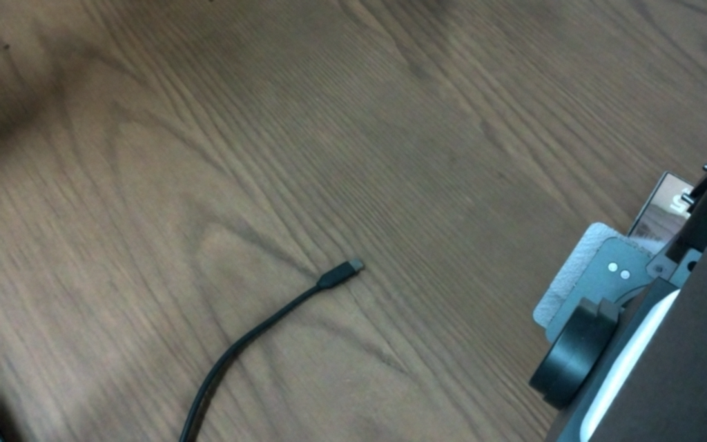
[INFO] the black charging cable at (x=306, y=294) z distance from camera: 49.1 cm
[INFO] farther from viewpoint the surface at (x=645, y=28) vs the surface at (x=530, y=438): The surface at (x=645, y=28)
[INFO] depth of the surface at (x=427, y=347): 48.1 cm
[INFO] the surface at (x=21, y=158) camera range: 54.2 cm
[INFO] Distance (the surface at (x=125, y=381), the black charging cable at (x=306, y=294)): 12.3 cm
[INFO] the surface at (x=125, y=381) depth (from camera): 45.3 cm
